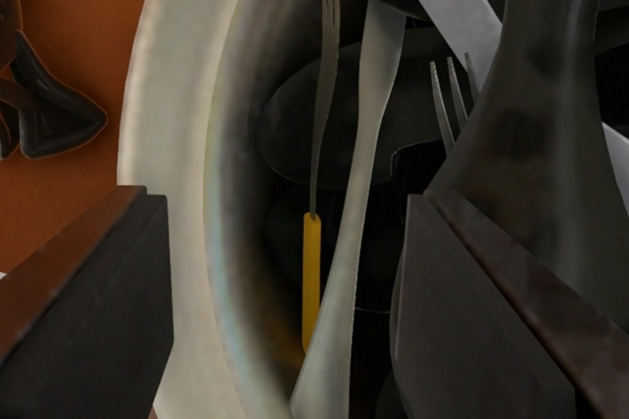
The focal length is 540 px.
How far away from the fingertips is the yellow handled fork seen at (309, 227)? No need to be exact. The fingertips are 0.08 m from the yellow handled fork seen at (309, 227).
How far away from the fingertips is the utensil seen at (328, 349)? No need to be exact. The fingertips are 0.08 m from the utensil seen at (328, 349).
How far away from the fingertips is the surface at (190, 400)? No need to be exact. The fingertips are 0.05 m from the surface at (190, 400).
How far away from the fingertips is the surface at (440, 101)? No need to be exact. The fingertips are 0.08 m from the surface at (440, 101).
How far away from the fingertips is the surface at (221, 9)? No need to be exact. The fingertips are 0.06 m from the surface at (221, 9).
